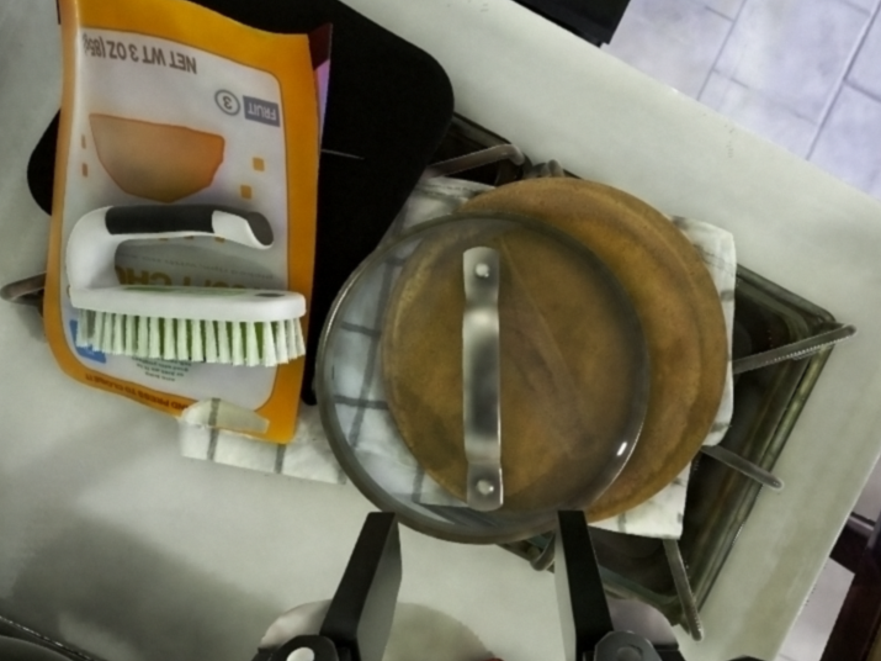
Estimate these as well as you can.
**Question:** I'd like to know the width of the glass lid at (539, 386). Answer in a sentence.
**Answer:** In reality, the glass lid at (539, 386) is 6.5 inches wide.

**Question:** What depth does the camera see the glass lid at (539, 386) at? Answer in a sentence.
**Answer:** The image puts the glass lid at (539, 386) at a depth of 9.5 inches.

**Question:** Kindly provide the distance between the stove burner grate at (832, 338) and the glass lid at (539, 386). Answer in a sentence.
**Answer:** The distance of the stove burner grate at (832, 338) from the glass lid at (539, 386) is about 6.7 inches.

